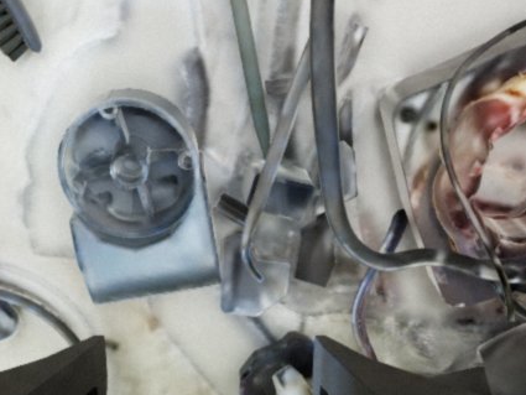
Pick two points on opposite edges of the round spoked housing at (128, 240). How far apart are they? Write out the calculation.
Physical span ≈ 4.9 cm
Edges: (81, 274), (207, 184)
Apparent span = sqrt((207 - 81)^2 + (274 - 184)^2) = 155 px
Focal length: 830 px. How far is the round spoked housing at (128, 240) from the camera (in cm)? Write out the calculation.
Distance = focal length * physical span / apparent span = 830 * 4.9 / 155 = 26.2 cm
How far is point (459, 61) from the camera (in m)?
0.247
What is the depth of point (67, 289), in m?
0.289
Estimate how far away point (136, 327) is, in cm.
29.6
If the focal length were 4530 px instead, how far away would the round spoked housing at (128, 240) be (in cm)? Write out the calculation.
Distance = focal length * physical span / apparent span = 4530 * 4.9 / 155 = 143.2 cm
